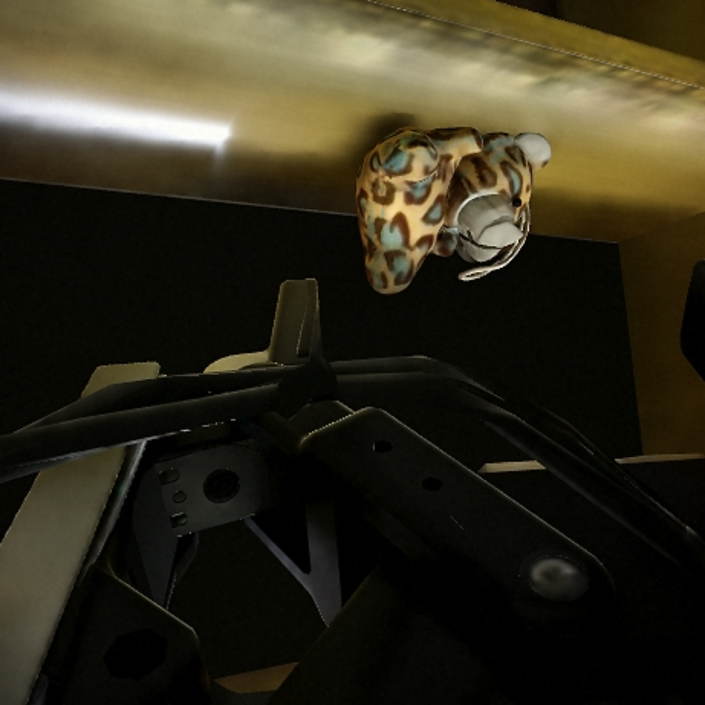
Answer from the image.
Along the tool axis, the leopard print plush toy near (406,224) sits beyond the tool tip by 6.6 cm.
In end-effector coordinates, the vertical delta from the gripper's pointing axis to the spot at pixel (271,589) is 13.6 cm down.
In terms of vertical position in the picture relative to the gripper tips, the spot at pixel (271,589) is further down.
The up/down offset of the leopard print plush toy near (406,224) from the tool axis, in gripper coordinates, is 1.0 cm down.
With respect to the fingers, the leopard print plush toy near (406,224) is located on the left.
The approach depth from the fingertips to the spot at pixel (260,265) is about 11.2 cm.
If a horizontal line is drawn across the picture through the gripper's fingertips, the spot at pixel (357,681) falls below it.
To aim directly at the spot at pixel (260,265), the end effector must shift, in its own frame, down.
